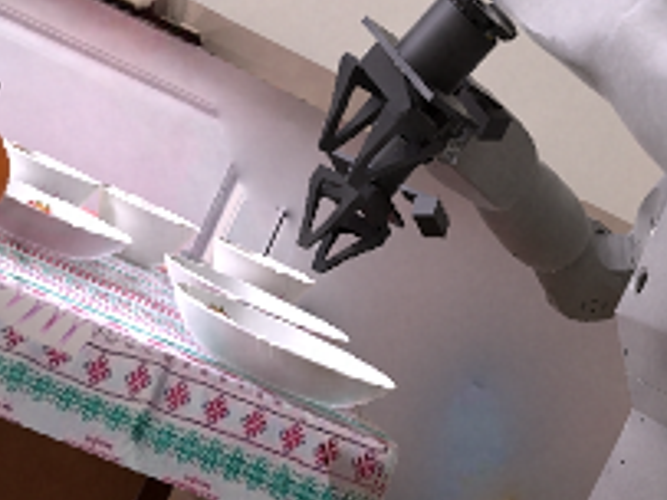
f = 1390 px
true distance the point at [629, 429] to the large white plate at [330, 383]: 48 centimeters
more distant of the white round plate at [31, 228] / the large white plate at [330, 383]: the white round plate
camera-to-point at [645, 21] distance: 88 centimeters
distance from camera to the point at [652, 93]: 85 centimeters
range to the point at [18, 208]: 109 centimeters
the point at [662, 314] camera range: 122 centimeters
